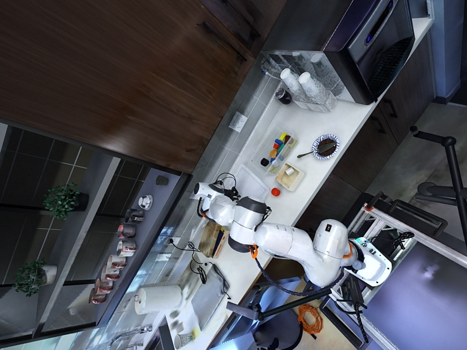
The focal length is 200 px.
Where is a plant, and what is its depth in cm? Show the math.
Location: (78, 198)
Edges: (59, 216), (71, 188)
Span in the image = √((71 − 59)² + (216 − 188)²) = 30 px
Physical span ≈ 13.2 cm
Distance from the camera = focal length × physical span / span in the image = 200 × 13.2 / 30 = 88.0 cm
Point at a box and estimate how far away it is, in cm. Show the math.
Location: (225, 231)
Edges: (212, 258), (226, 227)
Span in the image = √((226 − 212)² + (258 − 227)²) = 34 px
Physical span ≈ 25.6 cm
Distance from the camera = focal length × physical span / span in the image = 200 × 25.6 / 34 = 150.6 cm
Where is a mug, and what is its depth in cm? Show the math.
Location: (126, 232)
Edges: (117, 230), (135, 231)
Span in the image = √((135 − 117)² + (231 − 230)²) = 18 px
Physical span ≈ 10.9 cm
Distance from the camera = focal length × physical span / span in the image = 200 × 10.9 / 18 = 121.1 cm
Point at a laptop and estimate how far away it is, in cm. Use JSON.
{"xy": [213, 278], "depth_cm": 155.4}
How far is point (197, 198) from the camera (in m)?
1.531
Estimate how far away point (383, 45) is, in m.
1.006
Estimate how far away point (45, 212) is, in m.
1.046
